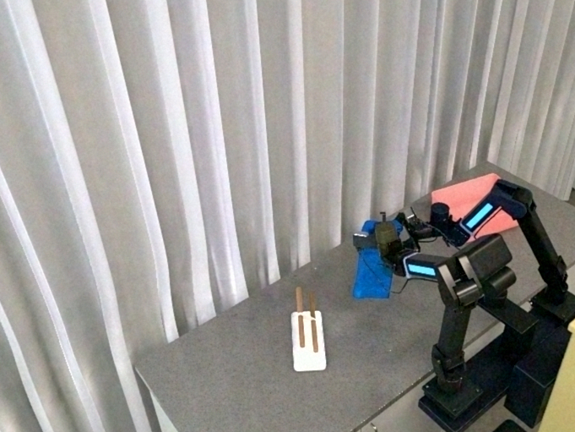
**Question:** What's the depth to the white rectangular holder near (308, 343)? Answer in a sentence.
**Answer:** I'd say 211 centimeters.

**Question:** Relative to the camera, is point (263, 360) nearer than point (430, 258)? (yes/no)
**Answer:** no

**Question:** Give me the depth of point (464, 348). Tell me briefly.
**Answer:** 211 centimeters from the camera.

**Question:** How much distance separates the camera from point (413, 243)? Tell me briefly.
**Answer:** Somewhere near 202 centimeters.

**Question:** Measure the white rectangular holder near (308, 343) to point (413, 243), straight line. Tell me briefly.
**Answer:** Somewhere around 49 centimeters.

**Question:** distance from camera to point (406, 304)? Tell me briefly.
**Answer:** Roughly 223 centimeters.

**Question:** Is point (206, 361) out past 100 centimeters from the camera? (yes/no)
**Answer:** yes

